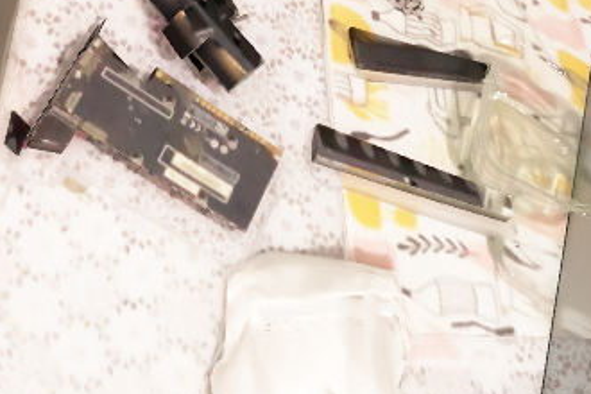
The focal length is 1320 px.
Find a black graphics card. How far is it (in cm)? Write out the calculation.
Location: (163, 135)
Edges: (59, 85), (248, 228)
Apparent span = sqrt((248 - 59)^2 + (228 - 85)^2) = 237 px
Actual span: about 15.3 cm
Depth = focal length * actual span / apparent span = 1320 * 15.3 / 237 = 85.2 cm
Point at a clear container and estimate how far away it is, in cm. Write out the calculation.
Location: (513, 142)
Edges: (531, 203), (556, 62)
Apparent span = sqrt((556 - 531)^2 + (203 - 62)^2) = 143 px
Actual span: about 10.9 cm
Depth = focal length * actual span / apparent span = 1320 * 10.9 / 143 = 100.6 cm
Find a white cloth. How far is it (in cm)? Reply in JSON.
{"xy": [278, 341], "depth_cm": 83.4}
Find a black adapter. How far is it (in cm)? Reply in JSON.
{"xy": [212, 38], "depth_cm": 88.0}
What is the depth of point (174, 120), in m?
0.869
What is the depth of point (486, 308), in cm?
92.3
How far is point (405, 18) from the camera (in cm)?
100.1
